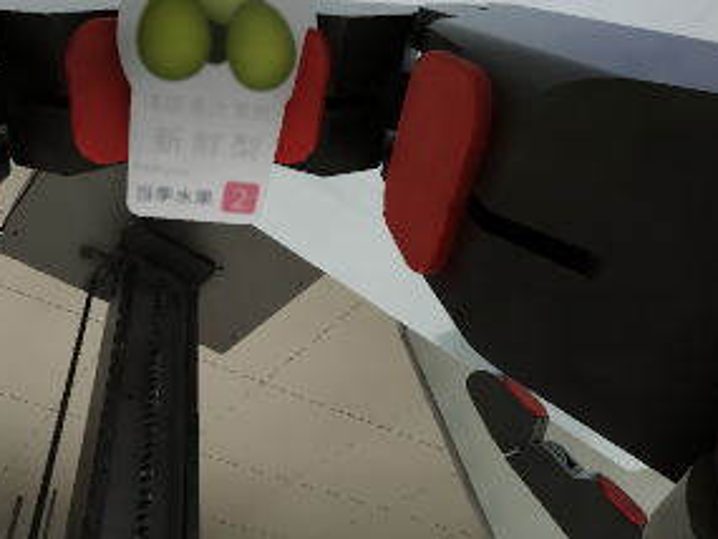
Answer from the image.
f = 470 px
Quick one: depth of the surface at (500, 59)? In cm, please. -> The surface at (500, 59) sits about 7.0 cm away.
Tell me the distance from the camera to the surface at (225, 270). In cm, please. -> Somewhere near 81.7 cm.
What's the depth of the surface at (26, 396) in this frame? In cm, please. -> About 156.2 cm.
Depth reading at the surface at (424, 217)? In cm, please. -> 8.3 cm or so.
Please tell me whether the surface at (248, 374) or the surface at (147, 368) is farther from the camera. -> It would be the surface at (248, 374).
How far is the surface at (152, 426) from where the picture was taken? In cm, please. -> Looks like 55.5 cm.
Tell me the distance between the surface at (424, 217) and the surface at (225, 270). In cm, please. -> ~77.9 cm
